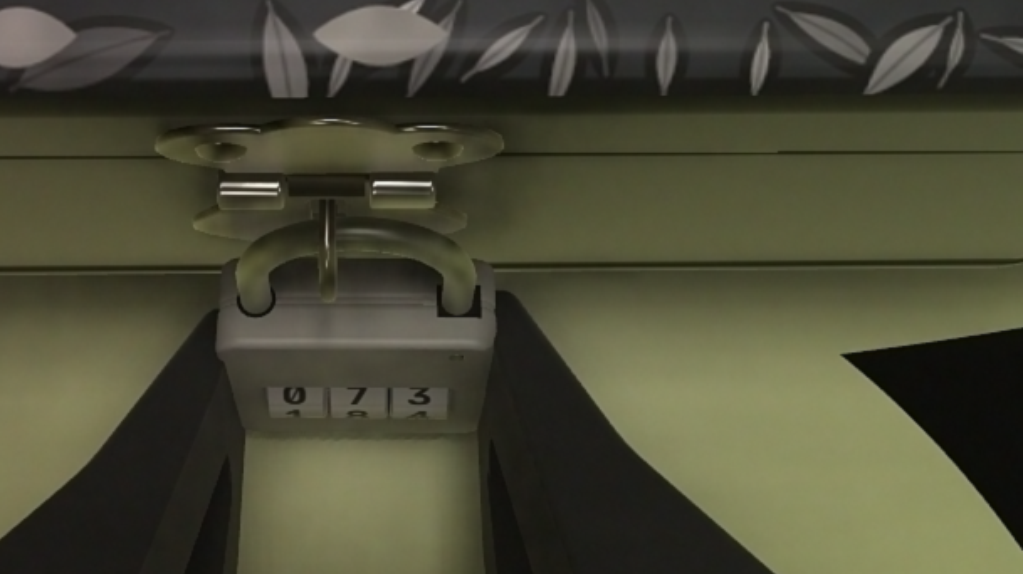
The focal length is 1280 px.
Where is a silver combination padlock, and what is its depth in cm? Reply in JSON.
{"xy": [405, 339], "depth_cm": 11.4}
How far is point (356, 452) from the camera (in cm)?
13.7
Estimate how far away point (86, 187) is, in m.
0.103
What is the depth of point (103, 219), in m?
0.115
